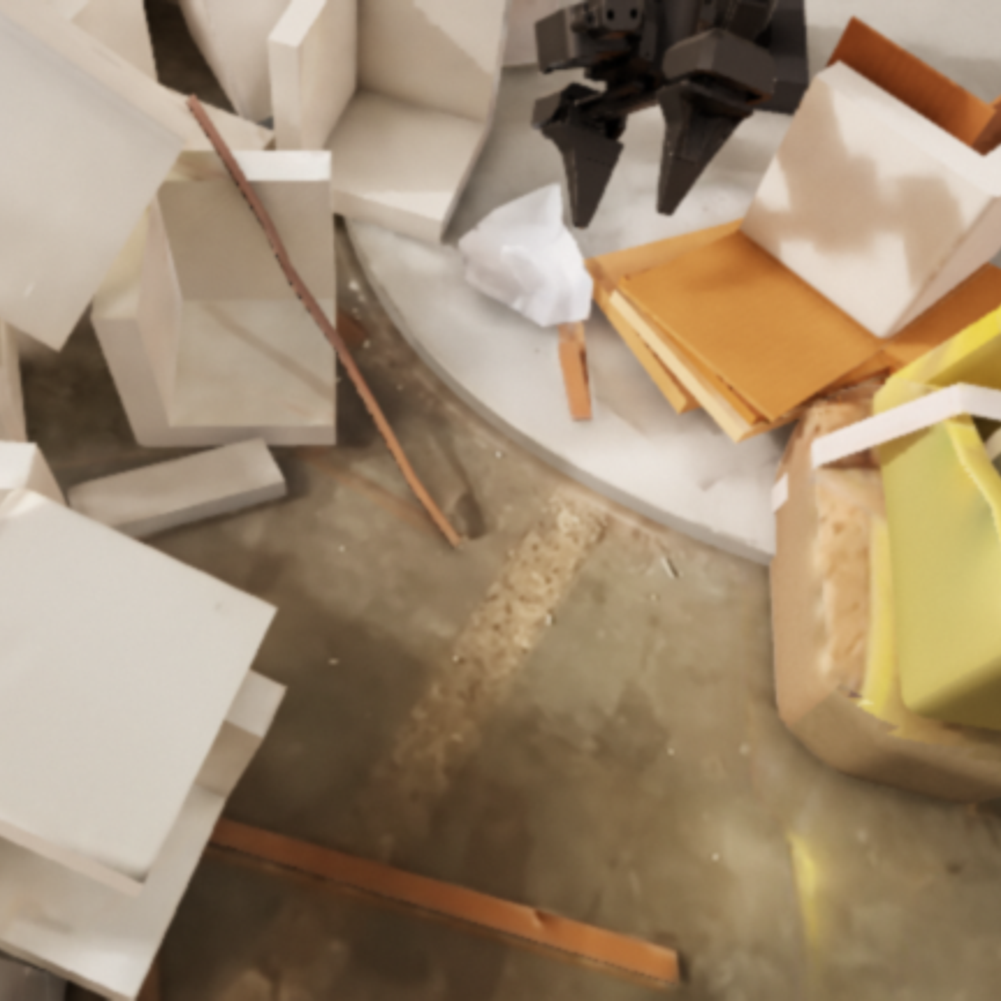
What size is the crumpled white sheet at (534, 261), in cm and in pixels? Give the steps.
Real size ≈ 10.3 cm
Opposite edges: (466, 284), (578, 248)
Apparent size = √((578 − 466)² + (284 − 248)²) = 118 px
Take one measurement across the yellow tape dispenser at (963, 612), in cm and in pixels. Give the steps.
Real size ≈ 28.4 cm
Opposite edges: (922, 354), (994, 799)
Apparent size = √((994 − 922)² + (799 − 354)²) = 451 px
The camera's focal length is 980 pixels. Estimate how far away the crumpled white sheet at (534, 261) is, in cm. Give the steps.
Distance = focal length × real size ÷ apparent size = 980 × 10.3 ÷ 118 = 85.5 cm
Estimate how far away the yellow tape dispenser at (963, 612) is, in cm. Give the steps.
Distance = focal length × real size ÷ apparent size = 980 × 28.4 ÷ 451 = 61.7 cm
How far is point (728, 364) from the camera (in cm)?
72.1
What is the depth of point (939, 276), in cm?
71.9
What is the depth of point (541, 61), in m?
0.651
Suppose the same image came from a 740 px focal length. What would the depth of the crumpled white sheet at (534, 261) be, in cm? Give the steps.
Distance = focal length × real size ÷ apparent size = 740 × 10.3 ÷ 118 = 64.6 cm
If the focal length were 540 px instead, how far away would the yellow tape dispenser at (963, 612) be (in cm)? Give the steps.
Distance = focal length × real size ÷ apparent size = 540 × 28.4 ÷ 451 = 34.0 cm
